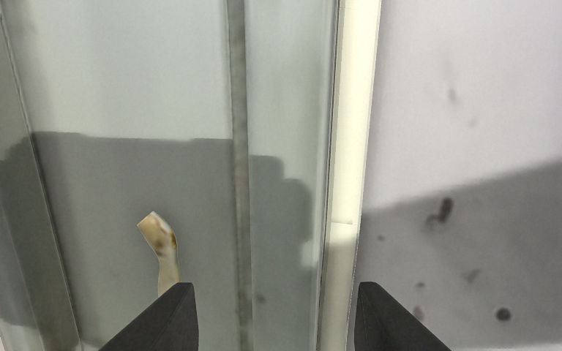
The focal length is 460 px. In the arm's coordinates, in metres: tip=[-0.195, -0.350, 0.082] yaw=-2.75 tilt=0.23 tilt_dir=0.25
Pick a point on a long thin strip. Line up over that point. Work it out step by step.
Long thin strip: pixel (350, 152)
Spot straight below the gripper: (316, 191)
Gap right in the image ≈ 0.008 m
Gap up in the image ≈ 0.008 m
Image right, in the arm's axes = (cos(yaw), sin(yaw)) = (cos(-2.75), sin(-2.75)) = (-0.924, -0.382)
Image up, in the arm's axes = (-sin(yaw), cos(yaw)) = (0.382, -0.924)
Move = gap right × image right + gap up × image up = 0.008 × (-0.924, -0.382) + 0.008 × (0.382, -0.924) = (-0.004, -0.010) m
Goal = tip + move = (-0.195, -0.350) + (-0.004, -0.010) = (-0.199, -0.360) m
Distance to move = √((-0.004)² + (-0.010)²) = 0.011 m
Lined up to begin with (within 0.02 m)? 0.011 < 0.02, so yes
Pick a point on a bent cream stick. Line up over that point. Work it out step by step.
Bent cream stick: pixel (169, 247)
Spot straight below the gripper: (316, 191)
Gap right in the image ≈ -0.054 m
Gap up in the image ≈ -0.035 m
Image right, in the arm's axes = (cos(yaw), sin(yaw)) = (cos(-2.75), sin(-2.75)) = (-0.924, -0.382)
Image up, in the arm's axes = (-sin(yaw), cos(yaw)) = (0.382, -0.924)
Move = gap right × image right + gap up × image up = -0.054 × (-0.924, -0.382) + (-0.035) × (0.382, -0.924) = (0.037, 0.053) m
Goal = tip + move = (-0.195, -0.350) + (0.037, 0.053) = (-0.158, -0.297) m
Distance to move = √(0.037² + 0.053²) = 0.065 m
Lined up to begin with (within 0.02 m)? 0.065 ≥ 0.02, so no
